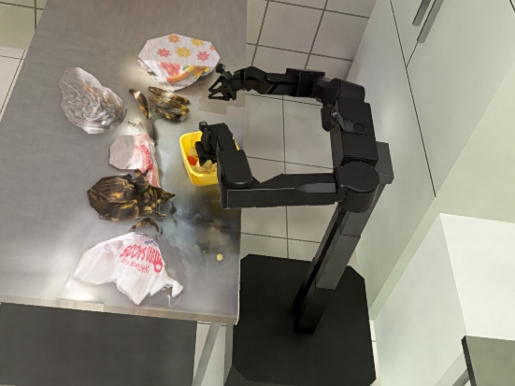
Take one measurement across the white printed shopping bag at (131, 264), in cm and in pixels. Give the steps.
Physical span ≈ 30.2 cm
Edges: (88, 248), (178, 282)
Span in the image = √((178 - 88)² + (282 - 248)²) = 96 px
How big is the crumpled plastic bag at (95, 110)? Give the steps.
Physical span ≈ 28.9 cm
Edges: (59, 81), (116, 126)
Span in the image = √((116 - 59)² + (126 - 81)²) = 73 px
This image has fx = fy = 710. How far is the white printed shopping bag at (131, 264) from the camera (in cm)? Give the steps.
Distance from the camera = focal length × physical span / span in the image = 710 × 30.2 / 96 = 223.4 cm
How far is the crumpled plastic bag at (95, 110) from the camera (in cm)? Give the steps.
Distance from the camera = focal length × physical span / span in the image = 710 × 28.9 / 73 = 281.1 cm
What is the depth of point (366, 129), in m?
2.250
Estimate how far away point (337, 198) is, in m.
2.107
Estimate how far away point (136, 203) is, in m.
2.371
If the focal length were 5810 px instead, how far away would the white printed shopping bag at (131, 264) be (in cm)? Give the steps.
Distance from the camera = focal length × physical span / span in the image = 5810 × 30.2 / 96 = 1827.7 cm
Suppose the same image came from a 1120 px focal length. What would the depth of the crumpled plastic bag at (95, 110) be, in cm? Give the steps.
Distance from the camera = focal length × physical span / span in the image = 1120 × 28.9 / 73 = 443.4 cm
